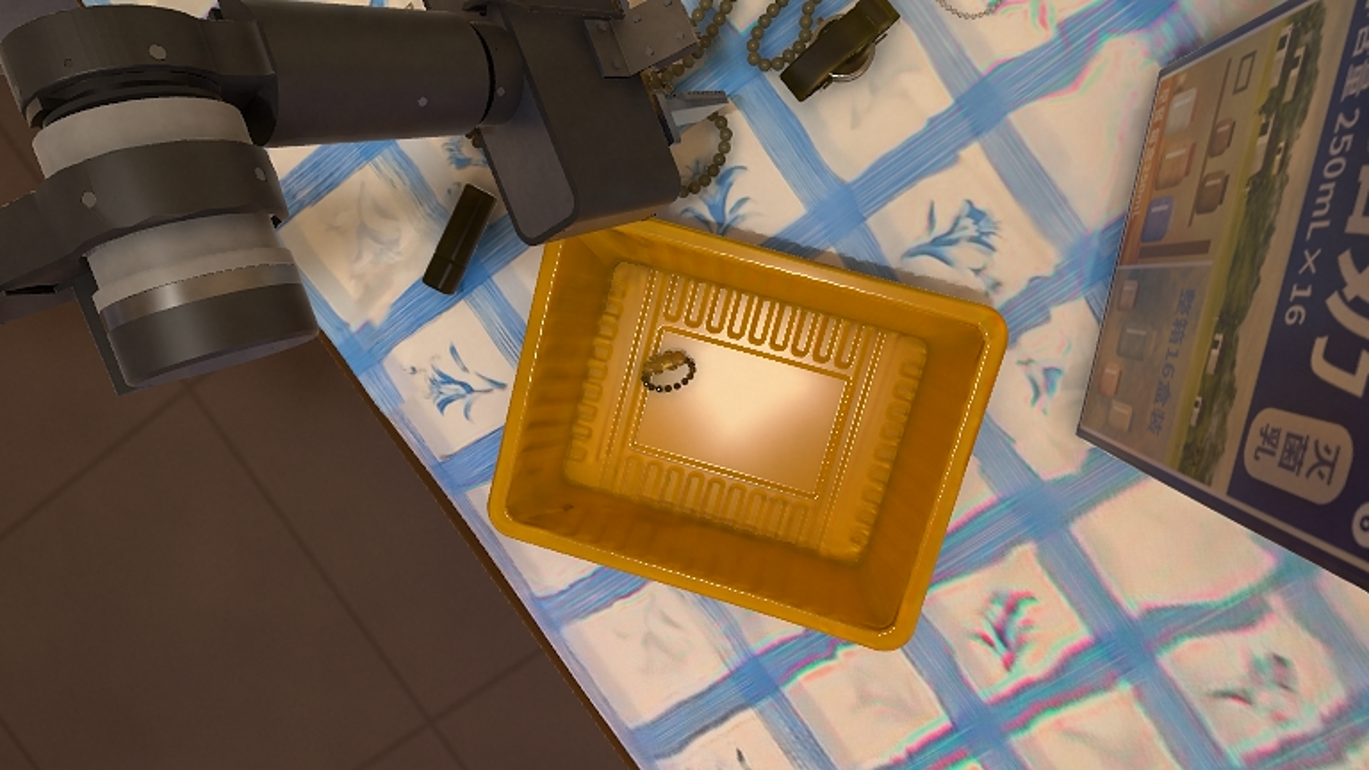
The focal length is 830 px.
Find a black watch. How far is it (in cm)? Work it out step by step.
Location: (842, 34)
Edge pixels: (814, 31), (867, 67)
Span in pixels = sqrt((867 - 814)^2 + (67 - 31)^2) = 64 px
Real span ≈ 4.0 cm
Depth = focal length * real span / span in pixels = 830 * 4.0 / 64 = 51.9 cm
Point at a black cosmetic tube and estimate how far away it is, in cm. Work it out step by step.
Location: (473, 205)
Edge pixels: (450, 259), (482, 189)
Span in pixels = sqrt((482 - 450)^2 + (259 - 189)^2) = 77 px
Real span ≈ 5.2 cm
Depth = focal length * real span / span in pixels = 830 * 5.2 / 77 = 56.1 cm
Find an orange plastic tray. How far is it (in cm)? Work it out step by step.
Location: (827, 366)
Edge pixels: (520, 351), (960, 486)
Span in pixels = sqrt((960 - 520)^2 + (486 - 351)^2) = 460 px
Real span ≈ 27.6 cm
Depth = focal length * real span / span in pixels = 830 * 27.6 / 460 = 49.8 cm
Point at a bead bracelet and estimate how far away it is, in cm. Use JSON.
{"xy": [664, 360], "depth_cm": 55.4}
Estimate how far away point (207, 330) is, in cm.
23.4
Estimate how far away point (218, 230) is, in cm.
24.0
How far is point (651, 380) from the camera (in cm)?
56.7
